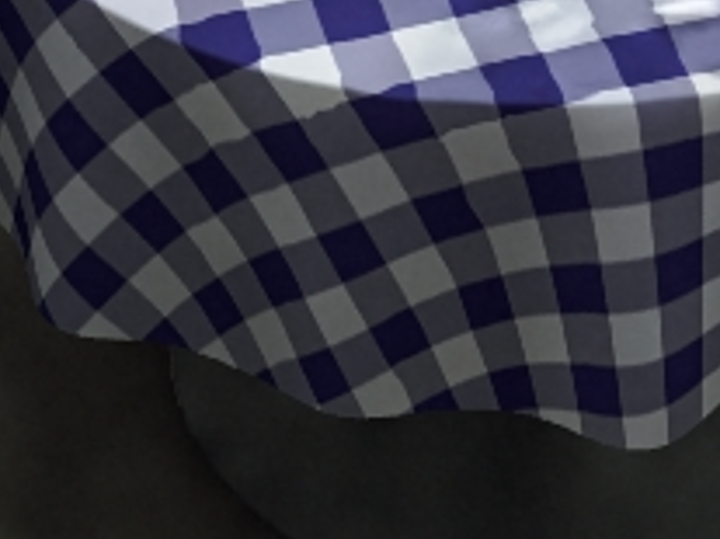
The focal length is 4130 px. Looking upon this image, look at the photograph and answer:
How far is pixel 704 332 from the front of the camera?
2.660 m

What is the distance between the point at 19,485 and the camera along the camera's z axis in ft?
10.742

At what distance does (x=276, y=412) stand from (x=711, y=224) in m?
0.779

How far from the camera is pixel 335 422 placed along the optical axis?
329.6 centimetres

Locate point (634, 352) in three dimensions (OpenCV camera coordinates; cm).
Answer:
(17.6, 5.4, 264.4)

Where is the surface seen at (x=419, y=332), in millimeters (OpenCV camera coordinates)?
(38, 40, 2670)

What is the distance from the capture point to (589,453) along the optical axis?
326.9 centimetres

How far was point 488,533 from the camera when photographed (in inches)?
126.75

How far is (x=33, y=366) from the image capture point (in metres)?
3.357

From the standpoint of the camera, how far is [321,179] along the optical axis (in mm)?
2585

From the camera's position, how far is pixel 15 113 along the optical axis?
2726 millimetres

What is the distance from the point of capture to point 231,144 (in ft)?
8.536

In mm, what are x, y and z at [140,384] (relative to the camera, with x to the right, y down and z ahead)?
(-176, 92, 3343)
